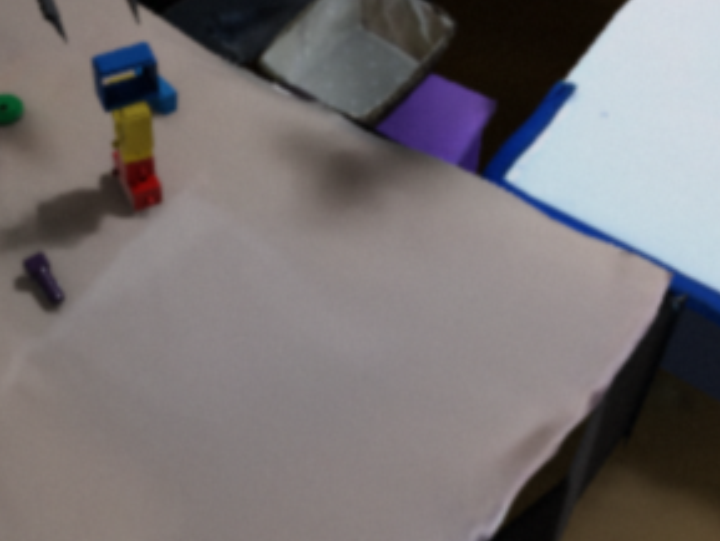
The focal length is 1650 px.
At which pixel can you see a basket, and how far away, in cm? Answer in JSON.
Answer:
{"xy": [382, 33], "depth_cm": 231.3}

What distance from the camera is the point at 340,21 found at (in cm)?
229.2

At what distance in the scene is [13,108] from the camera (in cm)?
203.1

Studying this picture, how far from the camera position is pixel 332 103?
2.249 metres

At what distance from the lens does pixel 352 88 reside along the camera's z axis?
2.265 m

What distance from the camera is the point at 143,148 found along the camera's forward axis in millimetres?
1866

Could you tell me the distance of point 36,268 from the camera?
6.122ft

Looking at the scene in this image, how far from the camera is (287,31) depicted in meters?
2.219

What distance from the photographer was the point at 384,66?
229.0cm
